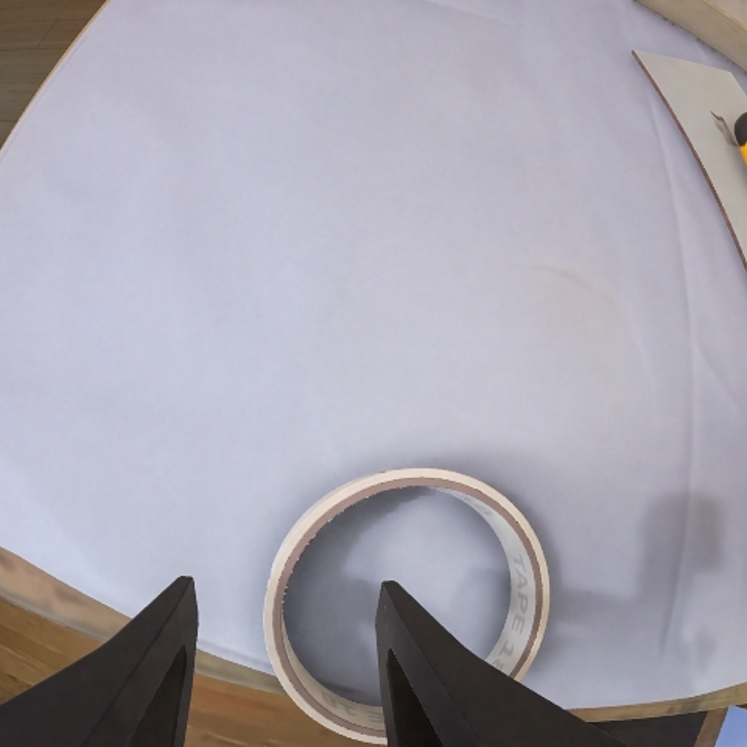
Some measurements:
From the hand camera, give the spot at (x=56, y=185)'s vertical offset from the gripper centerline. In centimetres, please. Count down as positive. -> -9
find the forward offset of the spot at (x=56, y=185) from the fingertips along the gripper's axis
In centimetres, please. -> 10
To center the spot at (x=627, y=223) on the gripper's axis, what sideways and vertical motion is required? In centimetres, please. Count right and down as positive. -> 14, -8
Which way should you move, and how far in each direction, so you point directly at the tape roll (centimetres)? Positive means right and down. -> 7, 3
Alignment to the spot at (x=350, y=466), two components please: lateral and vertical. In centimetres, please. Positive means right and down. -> 2, -1
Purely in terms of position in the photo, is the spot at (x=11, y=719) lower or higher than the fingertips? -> lower
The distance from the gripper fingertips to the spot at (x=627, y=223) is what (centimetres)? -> 19
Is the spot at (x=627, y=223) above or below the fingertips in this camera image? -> above
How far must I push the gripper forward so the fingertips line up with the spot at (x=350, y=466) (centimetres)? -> 5
